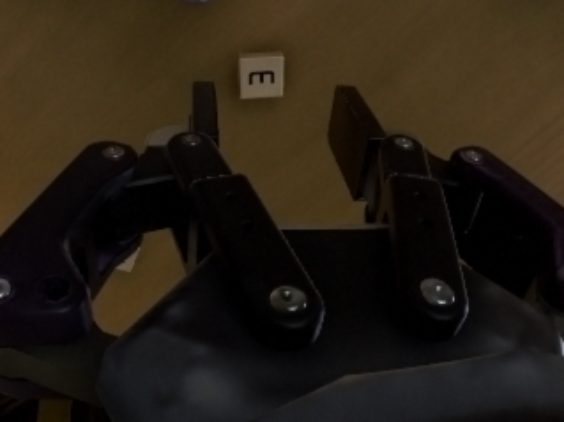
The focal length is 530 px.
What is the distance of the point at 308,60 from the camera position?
0.731ft

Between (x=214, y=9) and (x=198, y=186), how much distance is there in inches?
4.89

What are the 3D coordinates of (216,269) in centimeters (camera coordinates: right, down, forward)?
(-1.2, 1.1, 9.5)

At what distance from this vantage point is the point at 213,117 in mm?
141

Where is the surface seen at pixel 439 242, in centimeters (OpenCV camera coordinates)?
(2.9, 0.6, 9.6)

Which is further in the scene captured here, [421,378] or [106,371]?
[106,371]

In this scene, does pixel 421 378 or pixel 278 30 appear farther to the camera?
pixel 278 30

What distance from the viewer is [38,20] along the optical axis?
188mm

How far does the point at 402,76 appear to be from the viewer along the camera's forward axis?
236mm

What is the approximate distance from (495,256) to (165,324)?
0.086m

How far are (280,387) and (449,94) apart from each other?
207 millimetres

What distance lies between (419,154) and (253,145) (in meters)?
0.126

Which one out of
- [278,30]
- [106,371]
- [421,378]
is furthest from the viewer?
[278,30]

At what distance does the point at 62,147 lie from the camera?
0.227 metres

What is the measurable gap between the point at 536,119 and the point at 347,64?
0.121 meters

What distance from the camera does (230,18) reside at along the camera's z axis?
204 mm

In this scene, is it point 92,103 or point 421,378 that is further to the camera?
point 92,103

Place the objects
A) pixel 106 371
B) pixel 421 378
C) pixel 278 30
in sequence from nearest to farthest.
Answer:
pixel 421 378, pixel 106 371, pixel 278 30

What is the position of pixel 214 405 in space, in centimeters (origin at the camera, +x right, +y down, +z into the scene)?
(-0.9, 2.8, 7.2)

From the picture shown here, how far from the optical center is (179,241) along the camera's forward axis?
5.09 inches

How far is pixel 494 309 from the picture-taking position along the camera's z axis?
9.2 centimetres

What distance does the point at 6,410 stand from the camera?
64.24 inches

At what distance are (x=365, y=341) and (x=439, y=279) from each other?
0.017m
